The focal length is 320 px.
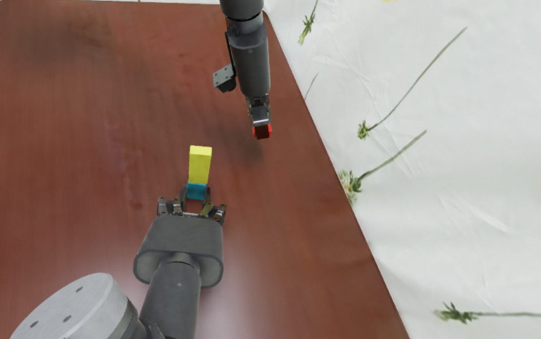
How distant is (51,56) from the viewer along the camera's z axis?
2.056 ft

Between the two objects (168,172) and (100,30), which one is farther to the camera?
(100,30)

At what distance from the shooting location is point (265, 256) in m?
0.529

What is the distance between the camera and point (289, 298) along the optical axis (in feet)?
1.655

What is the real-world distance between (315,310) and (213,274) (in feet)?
0.770

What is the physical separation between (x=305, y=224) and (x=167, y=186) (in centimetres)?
25.1

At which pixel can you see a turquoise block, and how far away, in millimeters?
[200, 189], 513 millimeters

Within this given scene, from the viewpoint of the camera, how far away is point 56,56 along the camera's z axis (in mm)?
629

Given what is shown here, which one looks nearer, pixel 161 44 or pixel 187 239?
pixel 187 239

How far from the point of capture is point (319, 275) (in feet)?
1.753

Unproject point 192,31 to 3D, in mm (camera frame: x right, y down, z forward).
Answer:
(-184, -326, 757)

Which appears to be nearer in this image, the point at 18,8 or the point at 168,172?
the point at 168,172

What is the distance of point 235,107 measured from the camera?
672mm

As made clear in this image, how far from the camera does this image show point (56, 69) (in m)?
0.613

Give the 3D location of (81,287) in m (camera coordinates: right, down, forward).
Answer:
(-0.108, 0.067, 0.184)

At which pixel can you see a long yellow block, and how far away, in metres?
(203, 158), 0.433 metres

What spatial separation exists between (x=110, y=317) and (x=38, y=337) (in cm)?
3.2

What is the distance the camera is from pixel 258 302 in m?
0.490

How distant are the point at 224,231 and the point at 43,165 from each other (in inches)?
12.16
